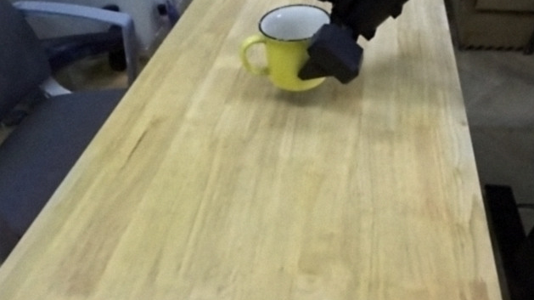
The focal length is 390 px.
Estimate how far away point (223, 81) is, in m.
0.627
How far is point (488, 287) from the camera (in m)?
0.364
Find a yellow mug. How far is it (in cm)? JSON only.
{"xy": [287, 50], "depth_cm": 49.5}
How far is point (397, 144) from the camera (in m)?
0.500
